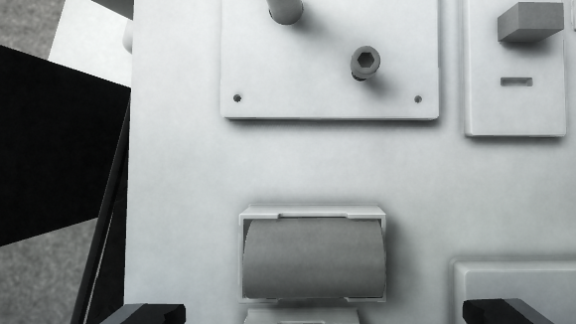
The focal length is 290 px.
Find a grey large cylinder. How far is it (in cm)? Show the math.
Location: (268, 271)
Edges: (243, 258), (385, 256)
Span in pixels = √((385 − 243)² + (258 − 256)²) = 142 px
Real span ≈ 5.7 cm
Distance from the camera = focal length × real span ÷ span in pixels = 290 × 5.7 ÷ 142 = 11.6 cm
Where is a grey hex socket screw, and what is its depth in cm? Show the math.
Location: (362, 61)
Edges: (350, 69), (379, 55)
Span in pixels = √((379 − 350)² + (69 − 55)²) = 32 px
Real span ≈ 1.4 cm
Distance from the camera = focal length × real span ÷ span in pixels = 290 × 1.4 ÷ 32 = 12.7 cm
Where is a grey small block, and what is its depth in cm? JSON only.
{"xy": [513, 21], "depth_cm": 13.5}
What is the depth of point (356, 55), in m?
0.126
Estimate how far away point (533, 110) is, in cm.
14.7
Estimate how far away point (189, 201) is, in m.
0.148
